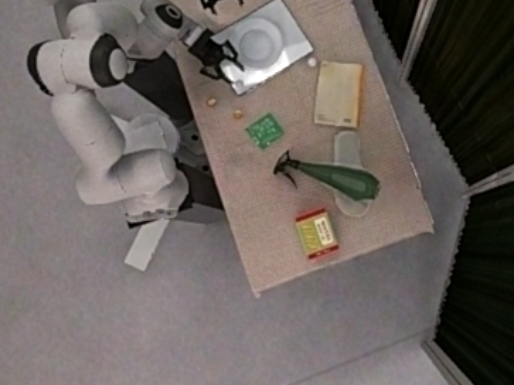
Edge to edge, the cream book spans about 0.14 metres.
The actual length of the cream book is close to 0.21 metres.
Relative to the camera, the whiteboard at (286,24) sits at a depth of 1.88 metres.
